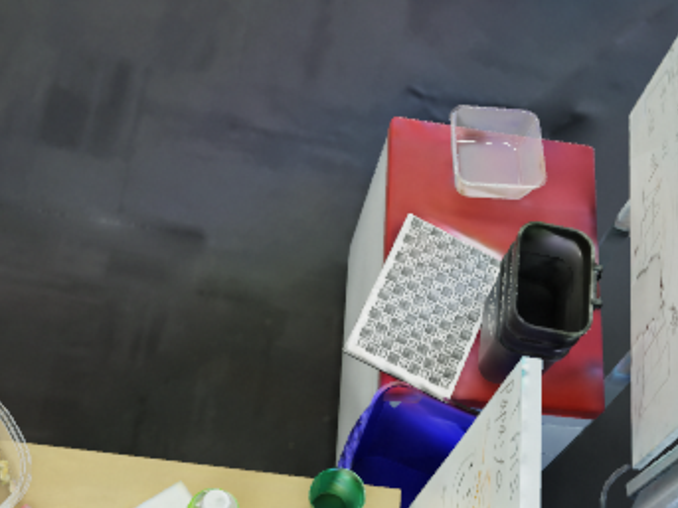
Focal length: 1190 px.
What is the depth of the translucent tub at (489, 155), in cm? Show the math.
Actual size: about 16.9 cm
Opposite edges: (452, 152), (543, 152)
Apparent size = 543 - 452 = 91 px
Distance from the camera = focal length * actual size / apparent size = 1190 * 16.9 / 91 = 221.0 cm
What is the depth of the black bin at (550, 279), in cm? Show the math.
Actual size: about 19.5 cm
Opposite edges: (552, 343), (560, 225)
Apparent size = sqrt((560 - 552)^2 + (343 - 225)^2) = 118 px
Distance from the camera = focal length * actual size / apparent size = 1190 * 19.5 / 118 = 196.7 cm
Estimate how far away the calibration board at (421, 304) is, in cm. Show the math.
Actual size: about 19.3 cm
Opposite edges: (375, 282), (476, 332)
Apparent size = sqrt((476 - 375)^2 + (332 - 282)^2) = 113 px
Distance from the camera = focal length * actual size / apparent size = 1190 * 19.3 / 113 = 203.2 cm
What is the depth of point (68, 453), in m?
1.612
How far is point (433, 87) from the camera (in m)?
2.934
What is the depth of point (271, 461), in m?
2.451
